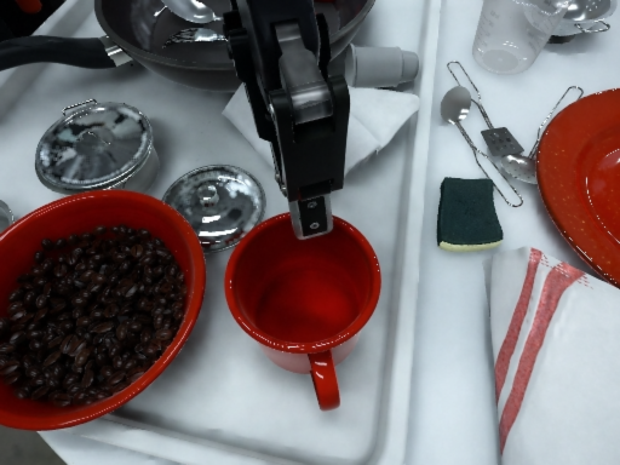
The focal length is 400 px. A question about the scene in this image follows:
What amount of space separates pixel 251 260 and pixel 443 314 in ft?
0.504

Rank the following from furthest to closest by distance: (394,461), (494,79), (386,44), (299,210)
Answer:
(386,44) > (494,79) > (394,461) > (299,210)

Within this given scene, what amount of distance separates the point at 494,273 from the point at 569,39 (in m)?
0.347

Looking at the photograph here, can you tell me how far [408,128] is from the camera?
396mm

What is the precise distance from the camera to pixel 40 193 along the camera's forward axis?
37.2cm

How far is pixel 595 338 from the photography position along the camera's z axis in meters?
0.252

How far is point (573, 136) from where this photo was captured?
0.371 metres

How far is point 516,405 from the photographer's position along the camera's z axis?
0.830 ft

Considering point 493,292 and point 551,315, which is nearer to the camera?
point 551,315

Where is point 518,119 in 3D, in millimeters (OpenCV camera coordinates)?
(212, -115, 408)

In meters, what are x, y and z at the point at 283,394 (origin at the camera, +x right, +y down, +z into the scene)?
(-0.018, 0.111, 0.275)

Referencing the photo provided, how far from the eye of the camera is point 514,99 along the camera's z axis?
0.423 meters

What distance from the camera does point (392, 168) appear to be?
1.224ft

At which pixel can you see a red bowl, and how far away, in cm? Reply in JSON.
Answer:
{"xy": [50, 216], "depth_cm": 29.5}

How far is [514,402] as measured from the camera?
0.255 m

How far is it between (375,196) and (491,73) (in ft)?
0.725

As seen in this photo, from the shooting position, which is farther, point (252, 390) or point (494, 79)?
point (494, 79)

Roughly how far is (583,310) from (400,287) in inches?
4.55

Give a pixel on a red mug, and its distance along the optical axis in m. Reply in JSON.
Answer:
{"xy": [303, 305], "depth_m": 0.306}

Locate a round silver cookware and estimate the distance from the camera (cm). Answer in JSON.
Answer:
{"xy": [102, 141], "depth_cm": 34.6}

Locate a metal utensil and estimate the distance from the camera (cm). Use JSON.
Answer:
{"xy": [521, 177], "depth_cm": 35.8}
